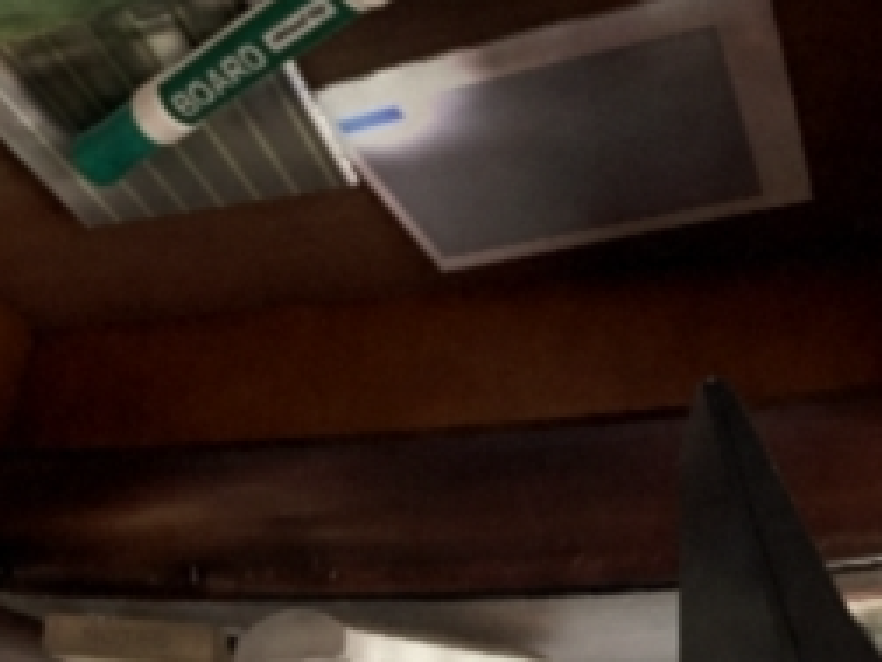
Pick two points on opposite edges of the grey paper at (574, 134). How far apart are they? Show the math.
Physical size ≈ 12.7 cm
Opposite edges: (370, 182), (790, 85)
Size in pixels = √((790 - 370)² + (182 - 85)²) = 431 px
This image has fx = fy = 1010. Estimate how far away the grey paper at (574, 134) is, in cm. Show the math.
Distance = focal length · physical size / size in pixels = 1010 · 12.7 / 431 = 29.8 cm
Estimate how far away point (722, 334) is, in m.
0.33
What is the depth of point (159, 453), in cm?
29.4
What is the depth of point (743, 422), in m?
0.09
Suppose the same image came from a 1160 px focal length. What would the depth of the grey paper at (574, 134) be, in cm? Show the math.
Distance = focal length · physical size / size in pixels = 1160 · 12.7 / 431 = 34.2 cm
